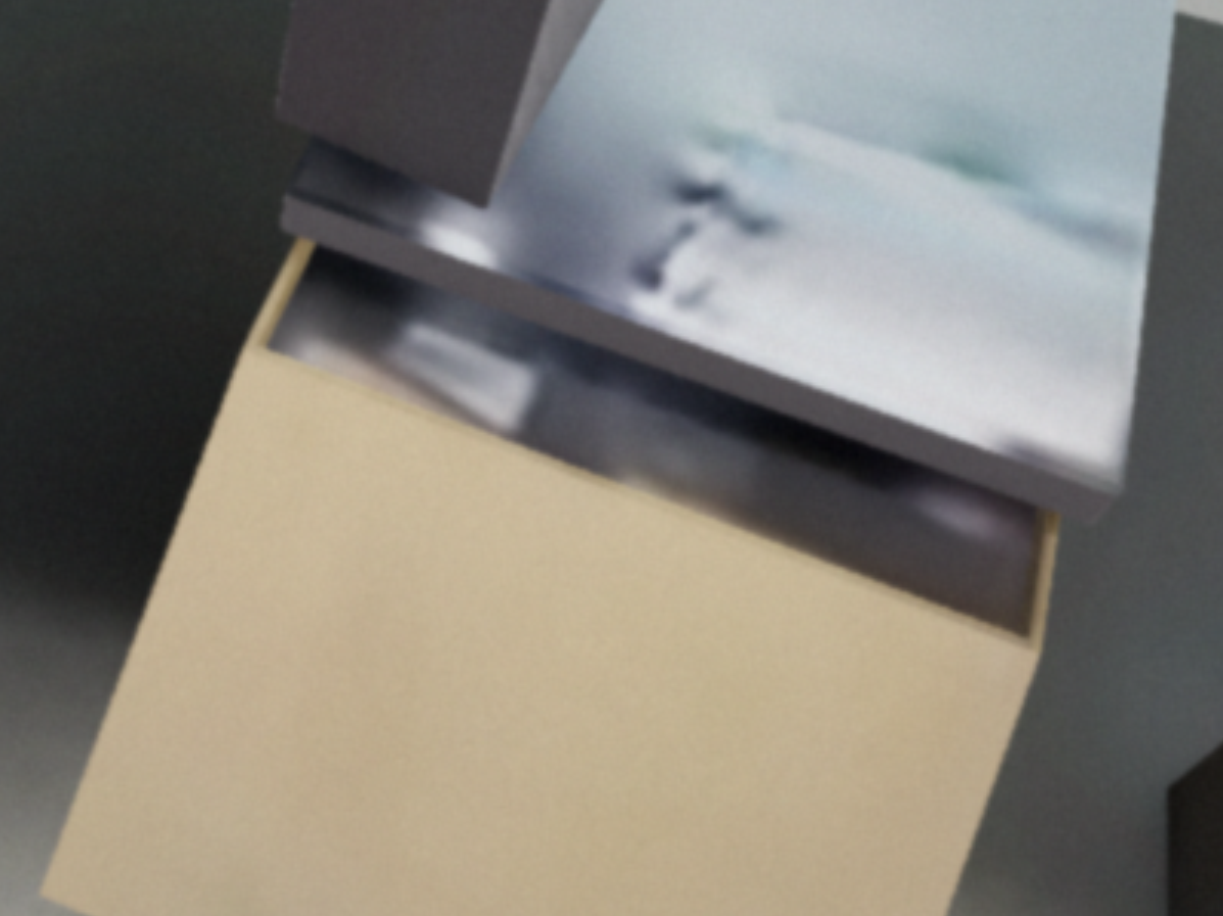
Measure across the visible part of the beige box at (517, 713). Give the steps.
Actual size ≈ 29.9 cm
Edge pixels: (156, 579), (958, 877)
Size in pixels = √((958 - 156)² + (877 - 579)²) = 856 px
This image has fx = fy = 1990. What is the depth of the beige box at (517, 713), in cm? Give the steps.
Distance = focal length × actual size / size in pixels = 1990 × 29.9 / 856 = 69.5 cm
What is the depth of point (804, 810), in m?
0.696
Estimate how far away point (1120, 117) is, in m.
0.823
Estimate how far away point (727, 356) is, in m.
0.725
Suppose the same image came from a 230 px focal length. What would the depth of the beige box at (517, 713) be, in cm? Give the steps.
Distance = focal length × actual size / size in pixels = 230 × 29.9 / 856 = 8.0 cm
